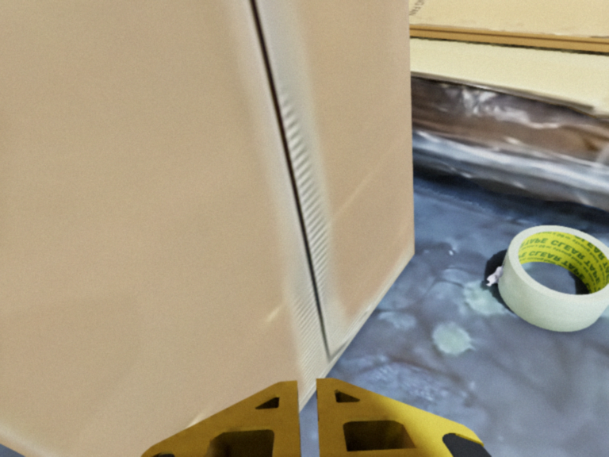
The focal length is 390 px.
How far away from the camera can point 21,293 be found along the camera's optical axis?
0.121 metres

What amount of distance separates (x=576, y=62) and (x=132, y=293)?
42.7 cm

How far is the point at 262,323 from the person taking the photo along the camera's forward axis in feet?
0.791

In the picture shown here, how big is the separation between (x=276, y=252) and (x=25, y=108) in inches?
5.57

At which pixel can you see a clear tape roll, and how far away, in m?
[509, 279], 0.382 m

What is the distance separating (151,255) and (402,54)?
0.237m

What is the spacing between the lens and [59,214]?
122mm

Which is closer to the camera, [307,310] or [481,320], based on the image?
[307,310]

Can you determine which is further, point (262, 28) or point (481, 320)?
point (481, 320)

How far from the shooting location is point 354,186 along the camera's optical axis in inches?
11.08

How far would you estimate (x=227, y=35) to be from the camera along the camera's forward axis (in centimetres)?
15.0

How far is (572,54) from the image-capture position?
37.2 centimetres

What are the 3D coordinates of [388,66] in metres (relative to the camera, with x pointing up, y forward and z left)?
(0.114, 0.276, -0.060)

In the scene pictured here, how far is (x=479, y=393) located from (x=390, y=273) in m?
0.136

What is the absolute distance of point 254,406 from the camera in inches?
3.03

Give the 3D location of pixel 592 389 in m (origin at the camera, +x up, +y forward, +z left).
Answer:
(-0.137, 0.334, -0.245)

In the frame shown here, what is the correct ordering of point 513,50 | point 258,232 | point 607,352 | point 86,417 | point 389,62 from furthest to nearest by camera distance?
point 513,50 → point 607,352 → point 389,62 → point 258,232 → point 86,417

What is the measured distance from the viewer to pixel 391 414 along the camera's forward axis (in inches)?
2.79
